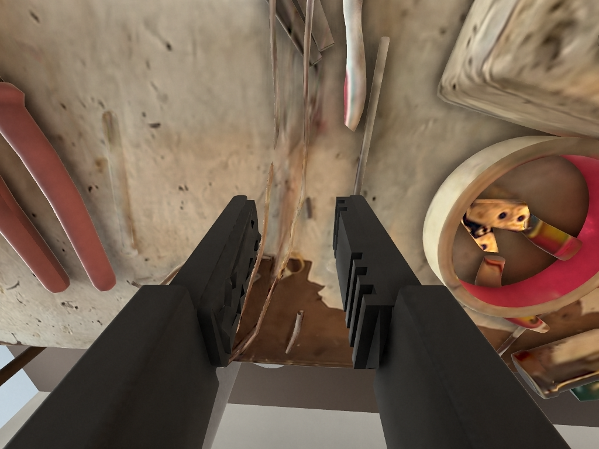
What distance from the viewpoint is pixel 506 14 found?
0.252ft

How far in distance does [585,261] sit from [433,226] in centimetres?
8.5

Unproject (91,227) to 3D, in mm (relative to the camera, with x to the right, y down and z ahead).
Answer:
(-131, 2, 155)

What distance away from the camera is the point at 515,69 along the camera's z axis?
7.4 centimetres

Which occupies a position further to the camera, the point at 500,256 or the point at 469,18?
the point at 500,256

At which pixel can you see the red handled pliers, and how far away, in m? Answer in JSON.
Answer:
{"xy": [55, 176], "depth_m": 0.137}

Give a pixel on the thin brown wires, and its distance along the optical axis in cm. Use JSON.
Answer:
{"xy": [294, 222], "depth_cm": 14.5}

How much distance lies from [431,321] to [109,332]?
3.4 centimetres

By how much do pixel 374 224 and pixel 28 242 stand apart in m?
0.220

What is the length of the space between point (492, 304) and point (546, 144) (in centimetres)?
8.2

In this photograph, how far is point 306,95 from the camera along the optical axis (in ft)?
0.383

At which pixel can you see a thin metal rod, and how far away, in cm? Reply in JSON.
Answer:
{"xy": [369, 126], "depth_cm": 12.0}

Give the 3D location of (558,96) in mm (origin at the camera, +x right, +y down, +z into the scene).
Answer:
(80, -40, 76)

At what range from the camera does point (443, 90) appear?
0.110 meters

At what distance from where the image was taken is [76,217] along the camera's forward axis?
0.146 meters

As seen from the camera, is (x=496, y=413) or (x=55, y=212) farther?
(x=55, y=212)

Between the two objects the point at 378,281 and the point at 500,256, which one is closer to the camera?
the point at 378,281

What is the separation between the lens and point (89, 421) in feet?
0.063

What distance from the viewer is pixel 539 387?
0.497 ft

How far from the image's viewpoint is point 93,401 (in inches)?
0.80
